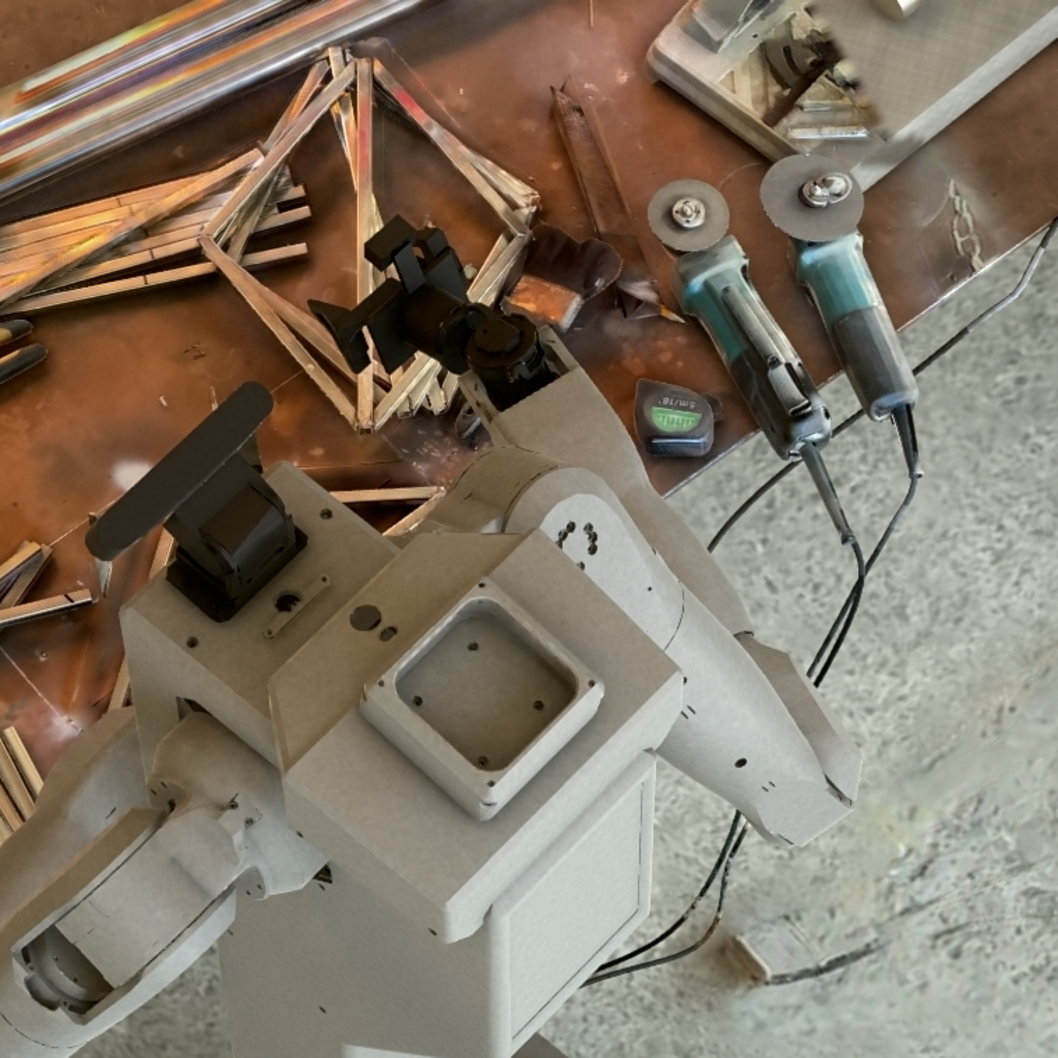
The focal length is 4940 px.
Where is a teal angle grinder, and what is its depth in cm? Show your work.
Pixel: (820, 261)
Edge pixels: (792, 154), (912, 416)
Size in the image = √((912 − 792)² + (416 − 154)²) = 288 px
Real size ≈ 28.2 cm
Distance from the camera = focal length × real size / size in the image = 4940 × 28.2 / 288 = 483.7 cm
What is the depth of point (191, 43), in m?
4.758
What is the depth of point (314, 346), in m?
4.594
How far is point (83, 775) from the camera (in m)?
4.090
